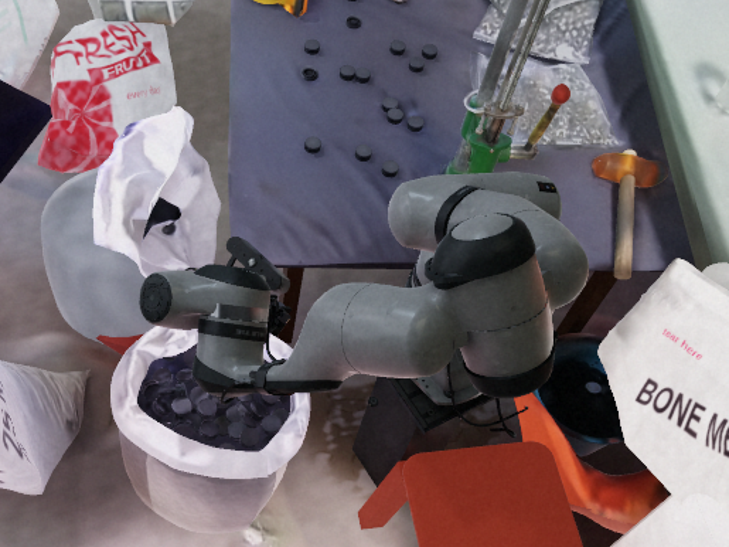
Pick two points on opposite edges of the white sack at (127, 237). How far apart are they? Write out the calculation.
Physical size: about 46.1 cm
Edge pixels: (56, 302), (208, 165)
Size in pixels = sqrt((208 - 56)^2 + (302 - 165)^2) = 205 px
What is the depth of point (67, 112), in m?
2.221
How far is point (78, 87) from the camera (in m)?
2.175
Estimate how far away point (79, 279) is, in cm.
187.0
